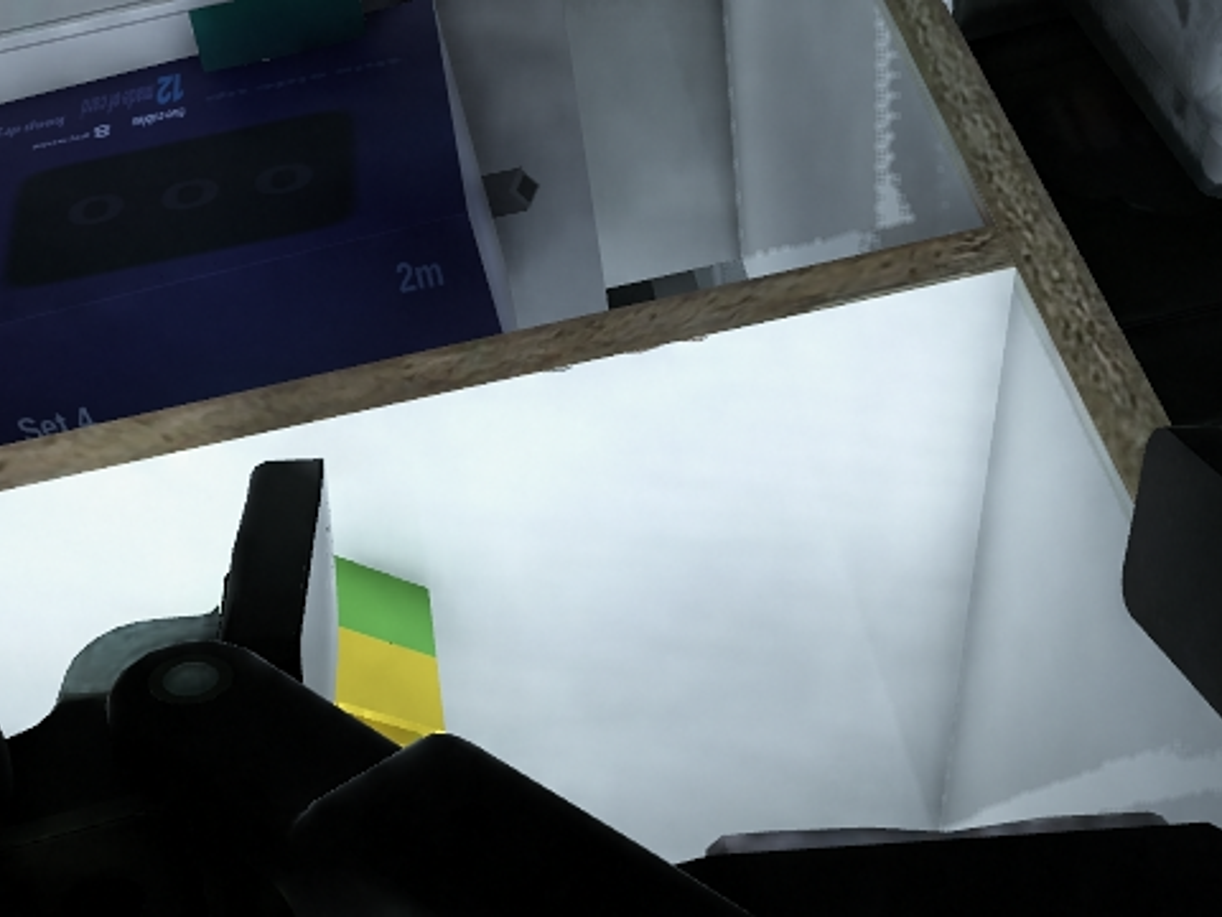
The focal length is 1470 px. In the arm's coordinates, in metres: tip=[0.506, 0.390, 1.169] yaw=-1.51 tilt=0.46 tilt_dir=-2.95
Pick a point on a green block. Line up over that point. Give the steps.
Green block: pixel (378, 612)
Spot straight below the gripper: above the picture
Gap right in the picture ≈ -0.039 m
Gap up in the picture ≈ -0.152 m
Picture right, in the arm's axes = (cos(yaw), sin(yaw)) = (cos(-1.51), sin(-1.51)) = (0.061, -0.998)
Picture up, in the arm's axes = (-sin(yaw), cos(yaw)) = (0.998, 0.061)
Move = gap right · picture right + gap up · picture up = -0.039 · (0.061, -0.998) + (-0.152) · (0.998, 0.061) = (-0.154, 0.030) m
New position = tip + move = (0.506, 0.390) + (-0.154, 0.030) = (0.352, 0.420) m
Distance to move = √((-0.154)² + 0.030²) = 0.157 m
Lined up already (within 0.02 m)? 0.157 ≥ 0.02, so no
